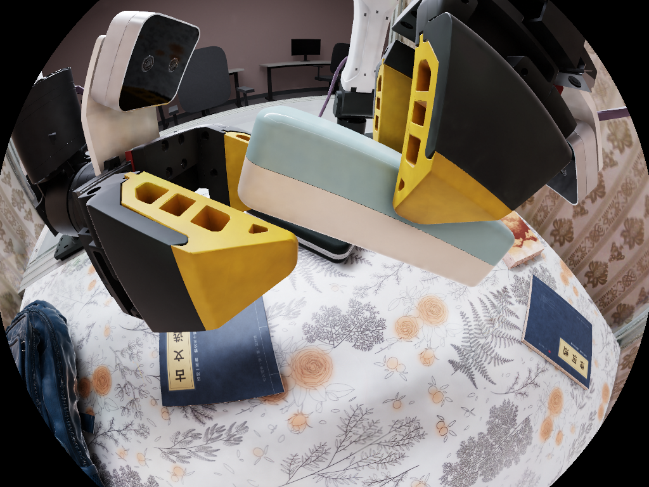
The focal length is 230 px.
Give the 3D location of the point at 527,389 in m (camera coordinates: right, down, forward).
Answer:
(0.241, 0.174, 0.153)

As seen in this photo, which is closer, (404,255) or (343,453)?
(404,255)

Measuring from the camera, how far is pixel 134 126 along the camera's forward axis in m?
0.081

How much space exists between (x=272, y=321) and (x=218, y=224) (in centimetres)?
17.9

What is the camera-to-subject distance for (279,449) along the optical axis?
0.138 metres

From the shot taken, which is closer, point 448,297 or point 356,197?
point 356,197

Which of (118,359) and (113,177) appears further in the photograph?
(118,359)

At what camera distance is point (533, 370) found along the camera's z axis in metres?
0.167

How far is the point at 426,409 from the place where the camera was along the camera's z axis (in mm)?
161

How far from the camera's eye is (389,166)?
7.8 centimetres

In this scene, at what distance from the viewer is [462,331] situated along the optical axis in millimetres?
214

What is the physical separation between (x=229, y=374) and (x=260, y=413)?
47 millimetres

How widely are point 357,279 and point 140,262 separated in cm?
23.2

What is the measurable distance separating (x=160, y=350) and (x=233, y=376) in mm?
89

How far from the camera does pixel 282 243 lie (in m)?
0.069

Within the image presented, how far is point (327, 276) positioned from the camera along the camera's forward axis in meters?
0.263

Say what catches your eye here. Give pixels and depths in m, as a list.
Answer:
- pencil case (308, 170): 0.079 m
- dark blue book (549, 321): 0.200 m

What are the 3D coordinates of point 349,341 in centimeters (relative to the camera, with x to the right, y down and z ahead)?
(2.5, 9.7, 21.2)
